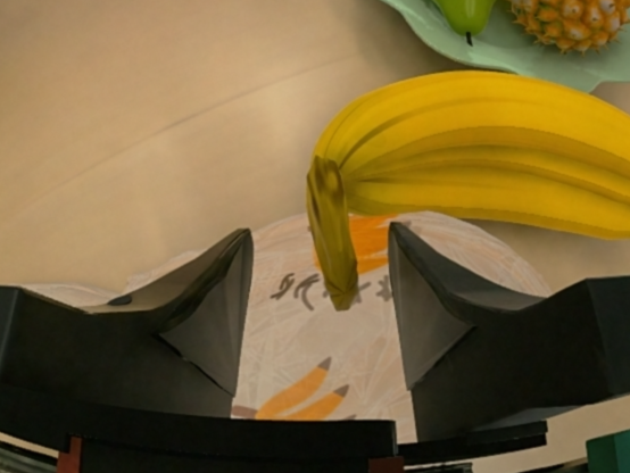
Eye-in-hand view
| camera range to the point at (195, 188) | 24.3 cm |
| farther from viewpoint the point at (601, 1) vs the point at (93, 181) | The point at (93, 181) |
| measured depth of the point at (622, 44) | 19.5 cm |
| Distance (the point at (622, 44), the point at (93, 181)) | 38.7 cm |
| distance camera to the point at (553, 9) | 18.2 cm |
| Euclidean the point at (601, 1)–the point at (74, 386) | 28.1 cm |
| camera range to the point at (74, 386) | 4.5 cm |
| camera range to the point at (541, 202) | 19.0 cm |
